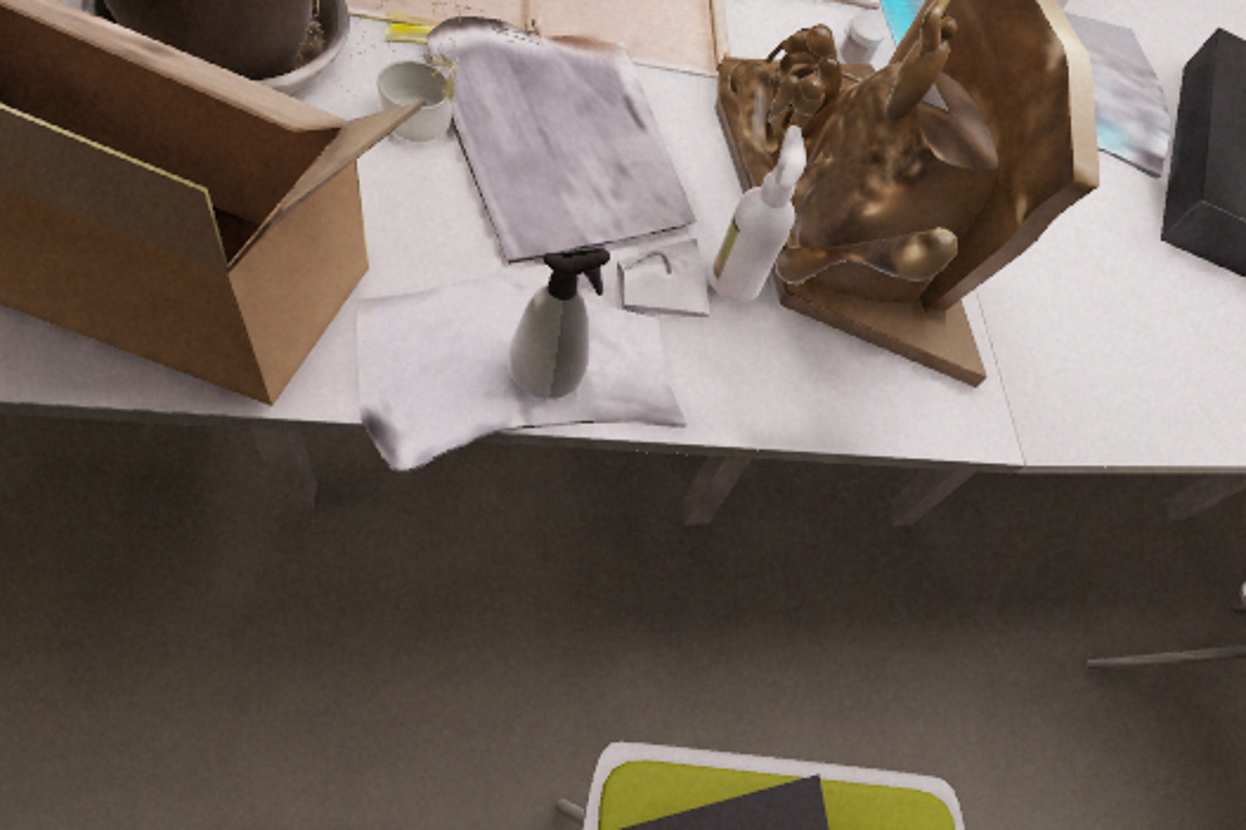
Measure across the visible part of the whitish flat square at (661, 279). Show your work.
True size ≈ 8.0 cm
Edge pixels: (658, 248), (666, 314)
Size in the image = √((666 - 658)² + (314 - 248)²) = 66 px
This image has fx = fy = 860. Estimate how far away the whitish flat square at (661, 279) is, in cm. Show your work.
Depth = focal length · true size / size in the image = 860 · 8.0 / 66 = 104.2 cm
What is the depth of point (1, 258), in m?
0.747
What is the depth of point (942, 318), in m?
1.136
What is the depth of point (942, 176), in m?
0.946
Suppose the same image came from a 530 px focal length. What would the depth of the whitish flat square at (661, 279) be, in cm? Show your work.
Depth = focal length · true size / size in the image = 530 · 8.0 / 66 = 64.2 cm
